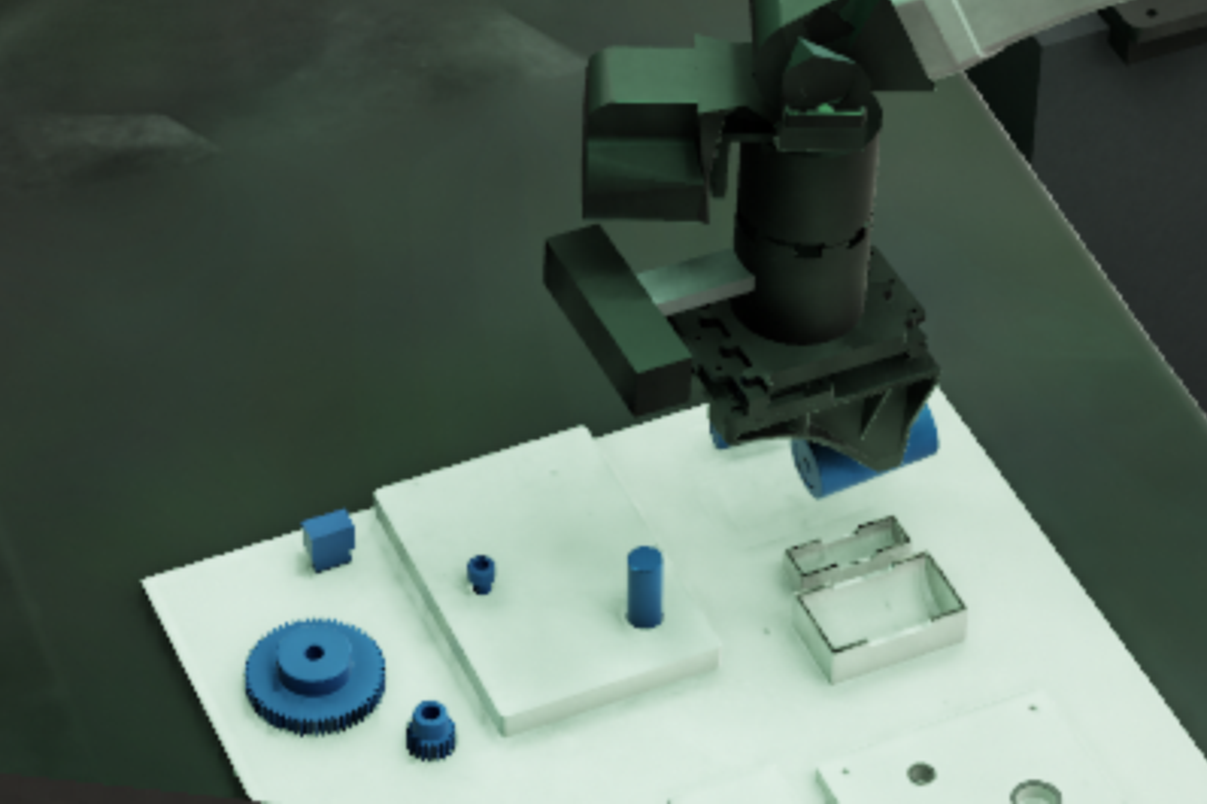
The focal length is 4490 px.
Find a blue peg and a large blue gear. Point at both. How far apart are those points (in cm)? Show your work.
Blue peg: at (641, 614), depth ≈ 196.7 cm
Large blue gear: at (301, 690), depth ≈ 195.2 cm
Offset across the image ≈ 15.2 cm
Depth offset = 196.7 - 195.2 = 1.5 cm
Straight-line distance = √(offset across the image² + depth offset²) = √(15.2² + 1.5²) = 15.3 cm
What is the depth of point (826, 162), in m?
1.813
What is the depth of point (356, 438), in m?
2.094
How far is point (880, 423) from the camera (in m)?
1.941
